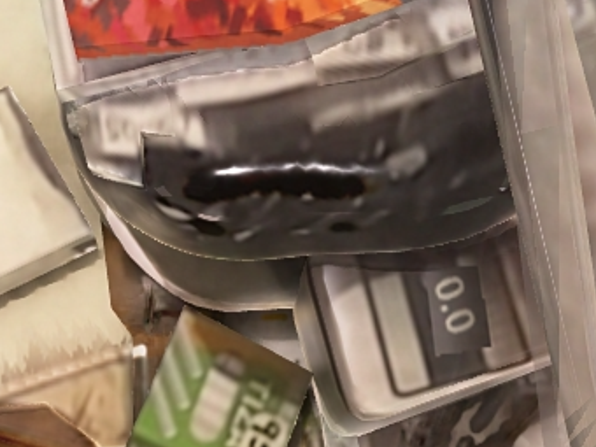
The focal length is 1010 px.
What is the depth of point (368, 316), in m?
0.41
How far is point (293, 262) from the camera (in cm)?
43.7
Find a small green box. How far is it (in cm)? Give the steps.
Pixel: (221, 423)
Endpoints: (153, 378), (290, 436)
Span in the image = √((290 - 153)² + (436 - 378)²) = 149 px
True span ≈ 6.7 cm
Depth = focal length × true span / span in the image = 1010 × 6.7 / 149 = 45.4 cm
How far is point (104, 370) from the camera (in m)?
0.48
